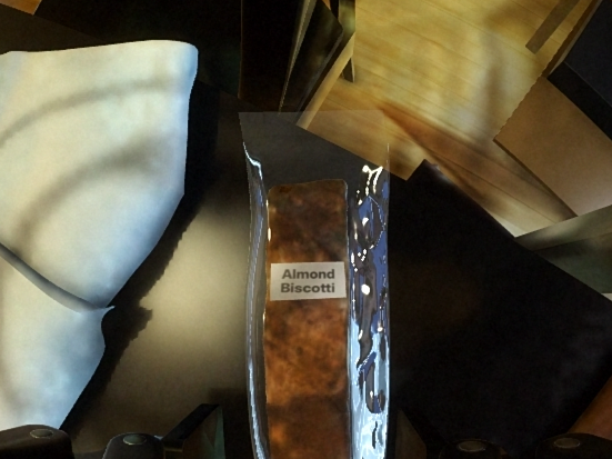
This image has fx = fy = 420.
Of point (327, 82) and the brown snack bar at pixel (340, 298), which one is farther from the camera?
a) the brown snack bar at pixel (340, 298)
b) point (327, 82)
b

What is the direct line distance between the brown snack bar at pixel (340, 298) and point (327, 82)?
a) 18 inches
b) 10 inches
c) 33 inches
a

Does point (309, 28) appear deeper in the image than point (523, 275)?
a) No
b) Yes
b

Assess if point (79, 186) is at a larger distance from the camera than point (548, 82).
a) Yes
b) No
b

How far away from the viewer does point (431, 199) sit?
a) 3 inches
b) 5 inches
b

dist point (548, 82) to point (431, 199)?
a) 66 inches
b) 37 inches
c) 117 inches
b

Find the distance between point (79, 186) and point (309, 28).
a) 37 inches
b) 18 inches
b

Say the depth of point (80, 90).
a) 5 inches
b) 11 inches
a

